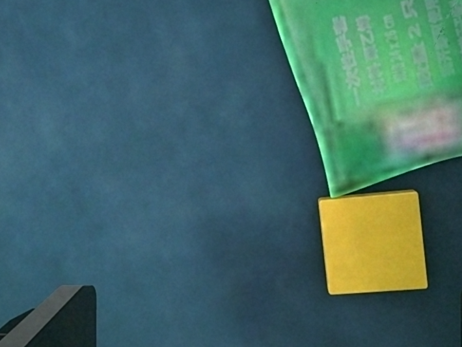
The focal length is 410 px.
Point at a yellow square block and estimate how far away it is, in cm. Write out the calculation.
Position in the image: (372, 230)
Opposite edges: (323, 247), (422, 238)
Apparent size = sqrt((422 - 323)^2 + (247 - 238)^2) = 99 px
Actual size: about 3.6 cm
Distance = focal length * actual size / apparent size = 410 * 3.6 / 99 = 14.9 cm
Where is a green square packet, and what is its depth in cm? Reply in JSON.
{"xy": [435, 63], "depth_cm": 14.3}
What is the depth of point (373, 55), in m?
0.14
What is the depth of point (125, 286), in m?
0.16
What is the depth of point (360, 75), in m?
0.15
